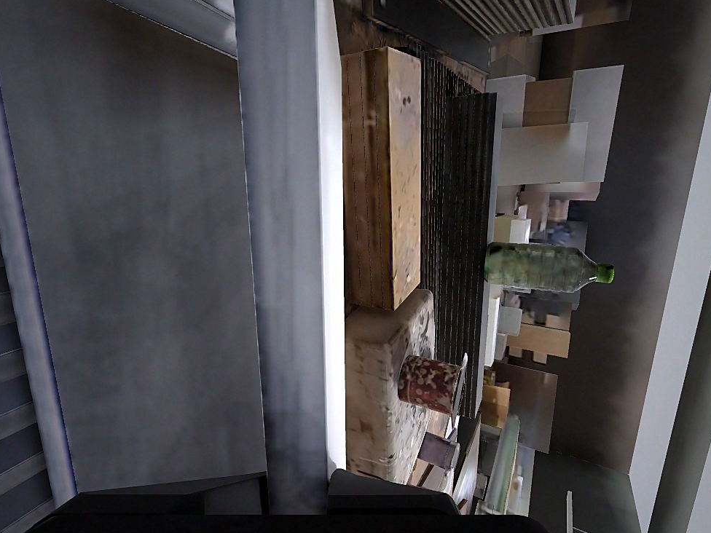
1. Determine the distance from the green capped clear bottle at (519, 262) to the surface at (483, 210).
About 11.1 centimetres.
2. Which is nearest the camera out of the surface at (175, 70) and the white board at (269, 17)?
Should be the white board at (269, 17).
3. What's the camera's distance to the surface at (379, 456)?
The surface at (379, 456) sits about 51.0 centimetres away.
4. What's the camera depth reading for the green capped clear bottle at (519, 262)?
The depth is 62.1 centimetres.
